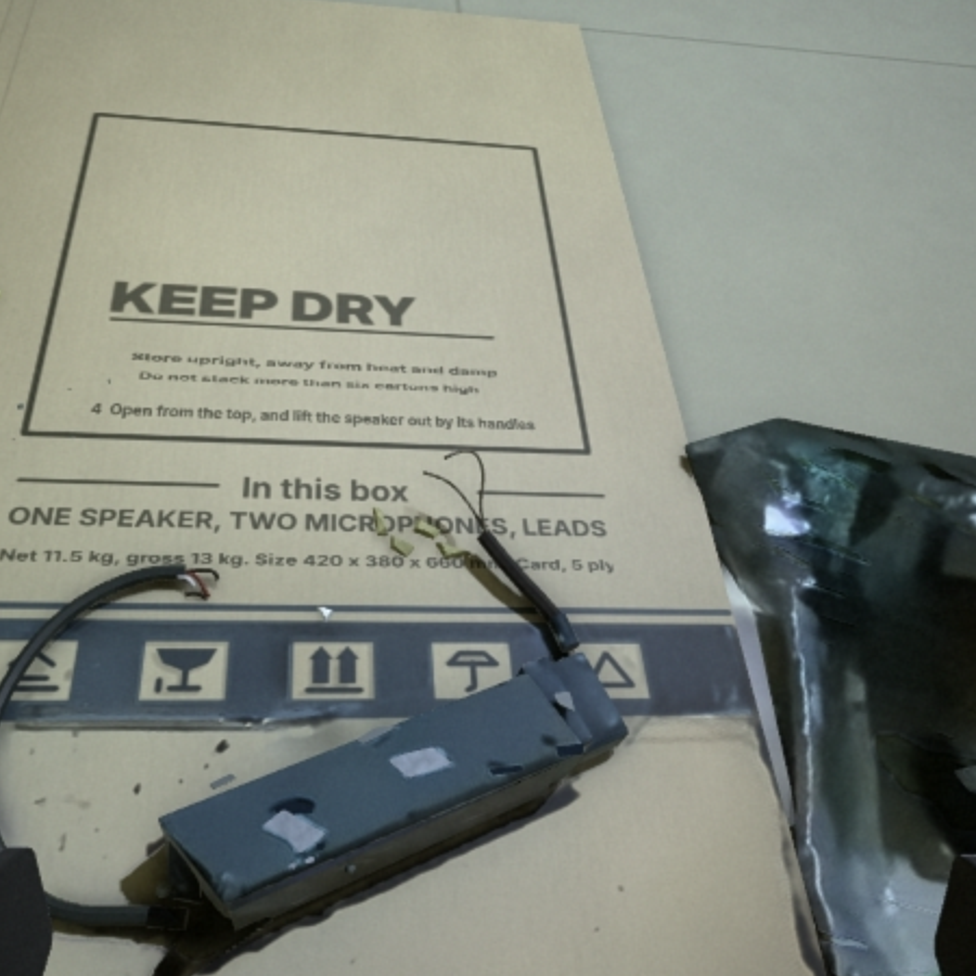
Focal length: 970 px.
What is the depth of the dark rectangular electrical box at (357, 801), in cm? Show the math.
Actual span ≈ 6.7 cm
Opposite edges: (330, 750), (390, 864)
Apparent span = √((390 − 330)² + (864 − 750)²) = 129 px
Distance = focal length × actual span / apparent span = 970 × 6.7 / 129 = 50.4 cm
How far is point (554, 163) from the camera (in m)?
0.834
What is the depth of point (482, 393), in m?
0.678
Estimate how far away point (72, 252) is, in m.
0.702
